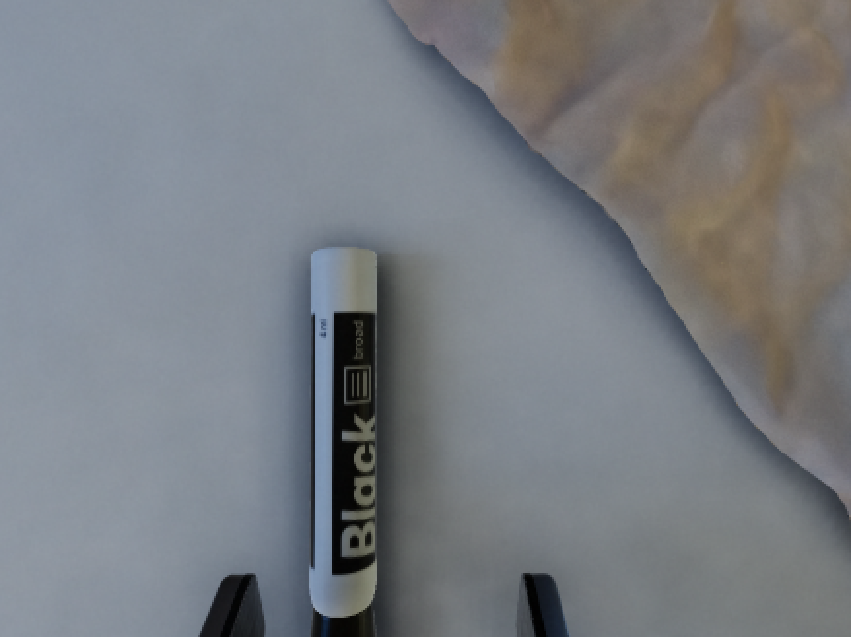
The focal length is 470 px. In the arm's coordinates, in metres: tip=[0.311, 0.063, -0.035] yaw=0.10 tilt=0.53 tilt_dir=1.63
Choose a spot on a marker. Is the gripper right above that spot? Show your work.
Marker: at (350, 455)
Spot straight below the gripper: (393, 528)
Error right in the image ≈ -0.011 m
Error up in the image ≈ 0.024 m
Image right, in the arm's axes = (cos(yaw), sin(yaw)) = (cos(0.10), sin(0.10)) = (0.995, 0.100)
Image up, in the arm's axes = (-sin(yaw), cos(yaw)) = (-0.100, 0.995)
Move = error right × image right + error up × image up = -0.011 × (0.995, 0.100) + 0.024 × (-0.100, 0.995) = (-0.013, 0.023) m
Target = tip + move = (0.311, 0.063) + (-0.013, 0.023) = (0.298, 0.086) m
Distance to move = √((-0.013)² + 0.023²) = 0.026 m
Lined up (within 0.02 m)? 0.026 ≥ 0.02, so no
